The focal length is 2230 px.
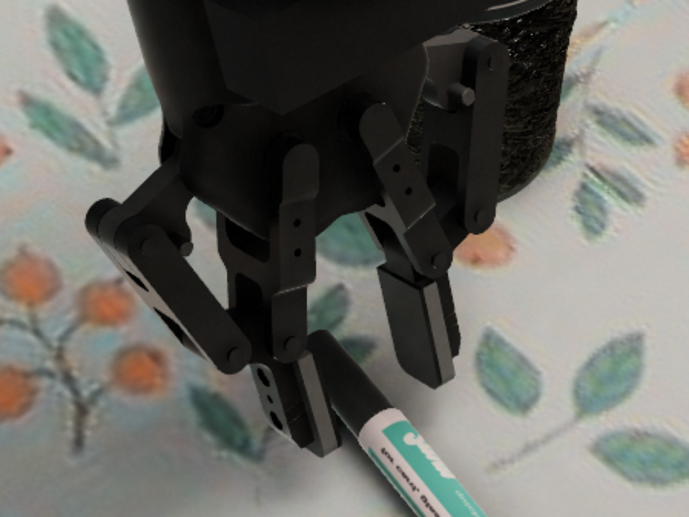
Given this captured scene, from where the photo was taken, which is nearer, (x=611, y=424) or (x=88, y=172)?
(x=611, y=424)

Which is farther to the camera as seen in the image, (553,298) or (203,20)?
(553,298)

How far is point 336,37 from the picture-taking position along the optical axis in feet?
1.748

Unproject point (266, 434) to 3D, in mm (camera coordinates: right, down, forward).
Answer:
(-24, 55, 696)

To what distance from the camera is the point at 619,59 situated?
805mm

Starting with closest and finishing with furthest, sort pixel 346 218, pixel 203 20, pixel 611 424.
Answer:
pixel 203 20
pixel 611 424
pixel 346 218

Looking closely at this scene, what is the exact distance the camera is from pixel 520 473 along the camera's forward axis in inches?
27.16

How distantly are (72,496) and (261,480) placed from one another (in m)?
0.058

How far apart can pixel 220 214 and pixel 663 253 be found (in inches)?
6.94

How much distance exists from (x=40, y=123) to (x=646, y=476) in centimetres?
24.6

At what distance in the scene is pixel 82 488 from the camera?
0.682 meters

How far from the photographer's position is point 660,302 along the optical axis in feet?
2.409

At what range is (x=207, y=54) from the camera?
583mm

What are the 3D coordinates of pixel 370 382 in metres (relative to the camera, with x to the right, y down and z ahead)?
(0.008, 0.039, 0.693)

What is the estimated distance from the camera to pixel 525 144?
2.537 feet

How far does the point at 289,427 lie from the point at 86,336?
0.309 ft

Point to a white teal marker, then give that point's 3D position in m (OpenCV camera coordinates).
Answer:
(415, 464), at (0.021, 0.062, 0.672)

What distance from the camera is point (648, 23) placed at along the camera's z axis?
817 millimetres
